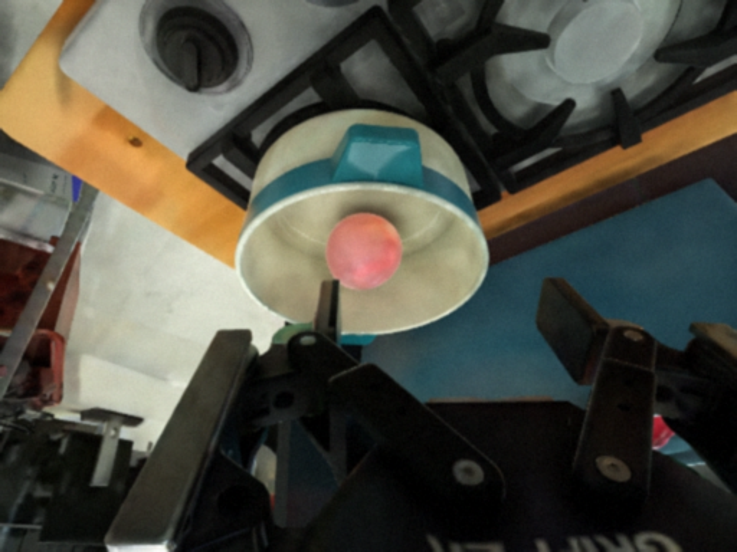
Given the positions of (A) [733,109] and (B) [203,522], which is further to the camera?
(A) [733,109]

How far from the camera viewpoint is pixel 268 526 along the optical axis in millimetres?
74

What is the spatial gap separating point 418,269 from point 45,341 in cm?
79.4

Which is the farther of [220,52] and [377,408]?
[220,52]

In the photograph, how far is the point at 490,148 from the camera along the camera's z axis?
0.244 meters

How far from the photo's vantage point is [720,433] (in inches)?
4.54

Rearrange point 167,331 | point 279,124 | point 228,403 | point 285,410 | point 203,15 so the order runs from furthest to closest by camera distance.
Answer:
point 167,331 > point 279,124 > point 203,15 > point 285,410 > point 228,403

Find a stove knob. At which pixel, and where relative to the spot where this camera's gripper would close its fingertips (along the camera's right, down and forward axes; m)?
(205, 39), offset (-0.098, -0.107, 0.016)

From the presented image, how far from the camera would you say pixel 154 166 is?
0.920 feet

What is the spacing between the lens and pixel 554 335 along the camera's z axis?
6.02 inches

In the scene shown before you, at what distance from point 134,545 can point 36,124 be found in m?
0.279

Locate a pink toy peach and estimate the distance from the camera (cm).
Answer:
(357,250), 23.5 cm

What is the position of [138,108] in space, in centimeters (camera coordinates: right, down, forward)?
(-12.1, -8.8, 23.0)

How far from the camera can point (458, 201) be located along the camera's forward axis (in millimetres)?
185

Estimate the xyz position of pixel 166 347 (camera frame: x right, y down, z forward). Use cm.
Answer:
(-80.2, 28.3, 173.0)

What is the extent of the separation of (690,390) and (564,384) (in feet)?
0.348

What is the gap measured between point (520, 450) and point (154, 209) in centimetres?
30.2

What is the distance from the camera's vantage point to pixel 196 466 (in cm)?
7.6

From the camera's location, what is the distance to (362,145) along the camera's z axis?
0.157 metres
